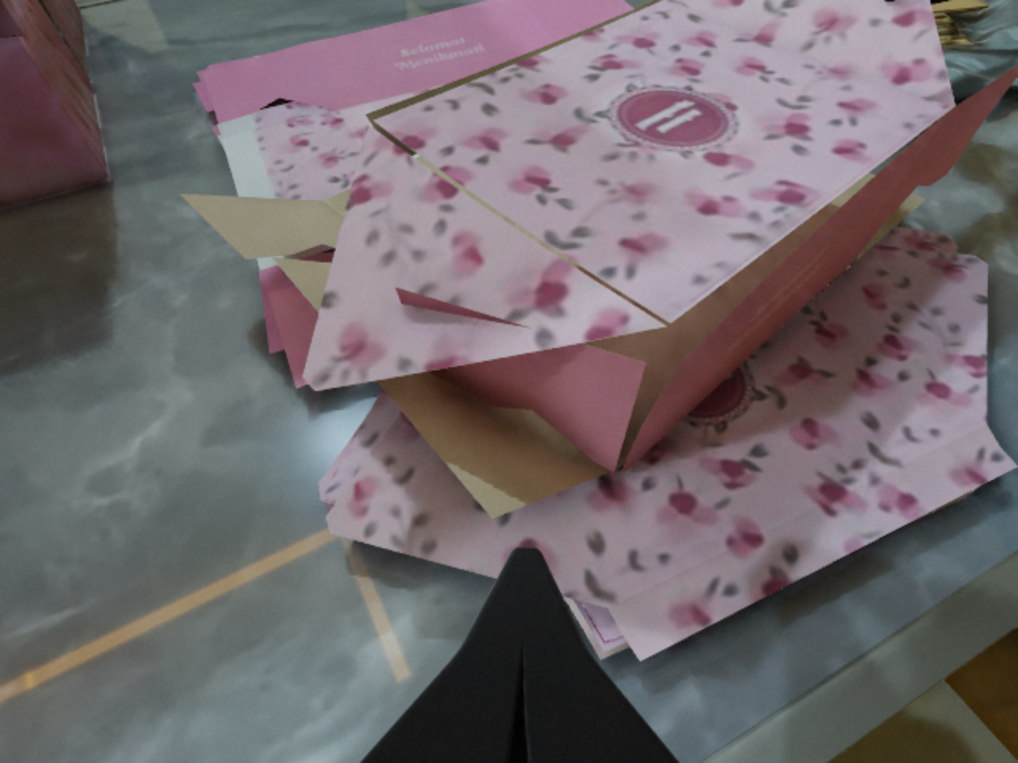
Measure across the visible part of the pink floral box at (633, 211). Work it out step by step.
Real size ≈ 13.7 cm
Edge pixels: (559, 40), (711, 390)
Size in the image = sqrt((711 - 559)^2 + (390 - 40)^2) = 382 px
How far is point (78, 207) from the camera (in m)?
0.305
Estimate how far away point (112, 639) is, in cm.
17.8
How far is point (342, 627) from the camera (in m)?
0.179
